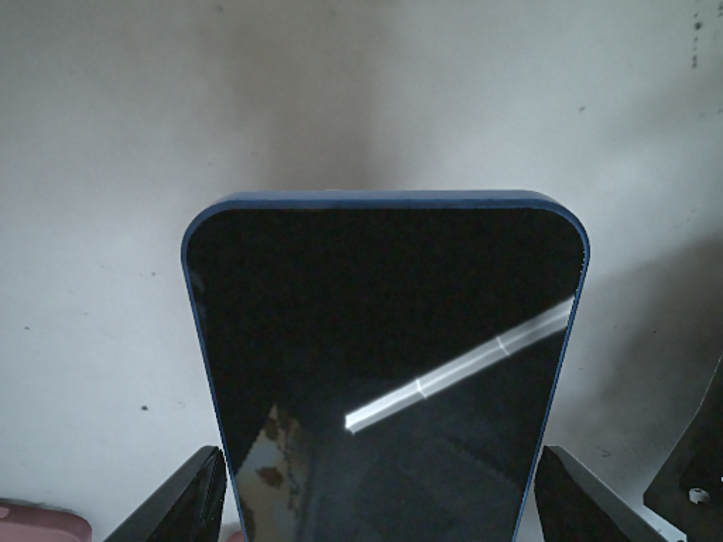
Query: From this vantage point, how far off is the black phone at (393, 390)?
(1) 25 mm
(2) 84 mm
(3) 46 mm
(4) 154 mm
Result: 2
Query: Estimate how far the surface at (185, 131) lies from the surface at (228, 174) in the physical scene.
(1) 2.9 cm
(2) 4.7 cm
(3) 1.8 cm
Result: 3
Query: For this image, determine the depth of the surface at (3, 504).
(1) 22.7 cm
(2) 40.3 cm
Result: 1
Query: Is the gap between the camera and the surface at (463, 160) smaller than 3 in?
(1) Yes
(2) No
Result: 2
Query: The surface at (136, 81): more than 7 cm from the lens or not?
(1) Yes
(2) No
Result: 1
